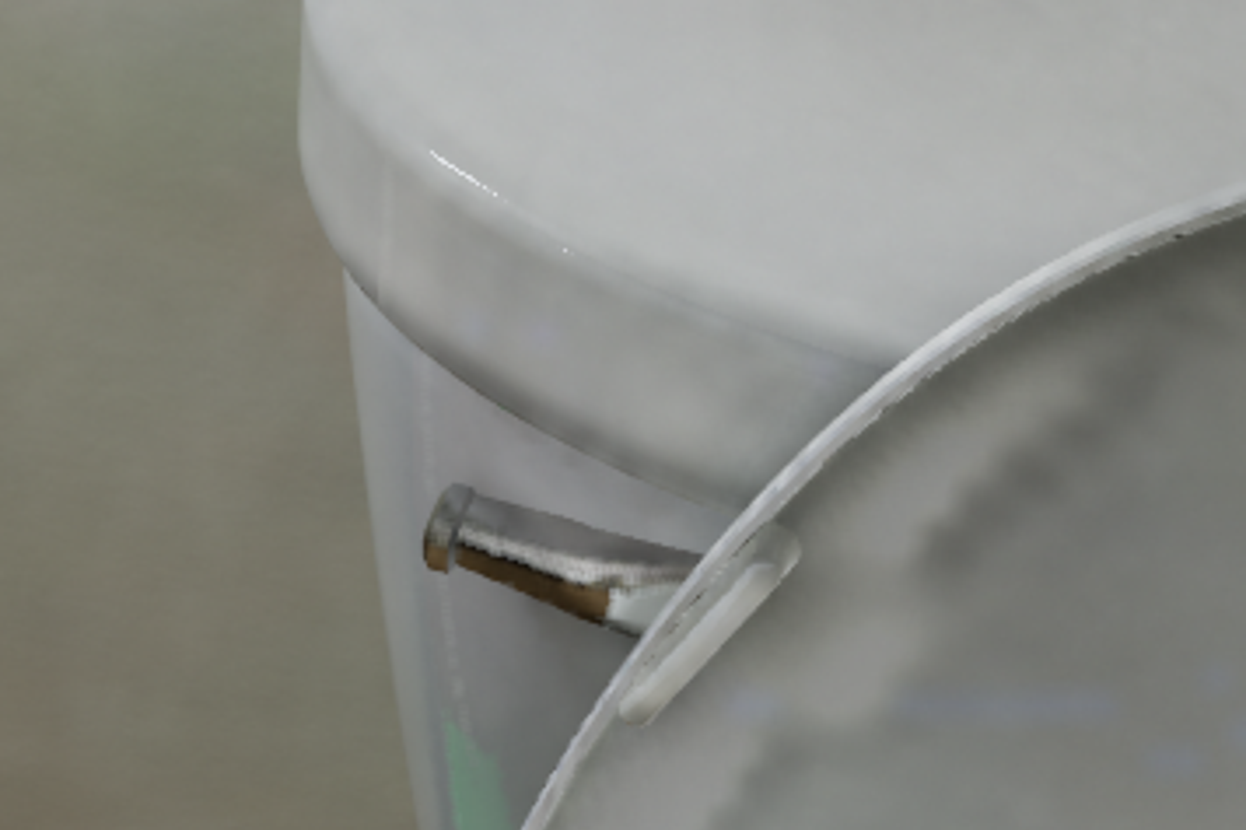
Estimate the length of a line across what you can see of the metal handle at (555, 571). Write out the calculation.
Real size ≈ 1.6 cm
Opposite edges: (546, 603), (571, 518)
Apparent size = √((571 - 546)² + (603 - 518)²) = 89 px
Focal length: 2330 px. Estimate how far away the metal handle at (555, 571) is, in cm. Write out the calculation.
Depth = focal length · real size / apparent size = 2330 · 1.6 / 89 = 41.9 cm
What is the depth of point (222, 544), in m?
0.75
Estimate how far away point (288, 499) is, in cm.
73.7
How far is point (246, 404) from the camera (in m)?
0.71
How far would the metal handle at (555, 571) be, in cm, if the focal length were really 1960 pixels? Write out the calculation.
Depth = focal length · real size / apparent size = 1960 · 1.6 / 89 = 35.2 cm
